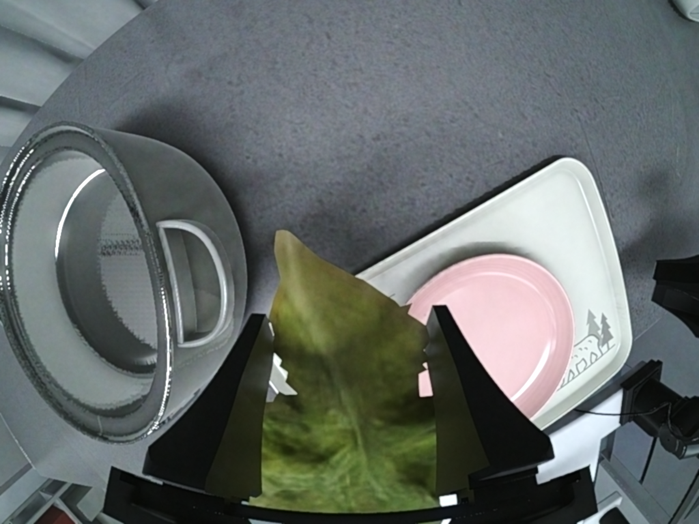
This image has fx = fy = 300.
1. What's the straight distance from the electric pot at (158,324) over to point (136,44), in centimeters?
About 34.7 centimeters.
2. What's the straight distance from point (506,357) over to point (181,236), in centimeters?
About 29.5 centimeters.
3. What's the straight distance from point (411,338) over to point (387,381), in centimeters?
About 2.2 centimeters.
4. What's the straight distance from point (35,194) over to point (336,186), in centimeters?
About 28.1 centimeters.
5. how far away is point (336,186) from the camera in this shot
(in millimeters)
Roughly 257 millimeters.
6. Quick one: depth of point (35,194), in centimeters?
Point (35,194) sits about 16.0 centimeters away.
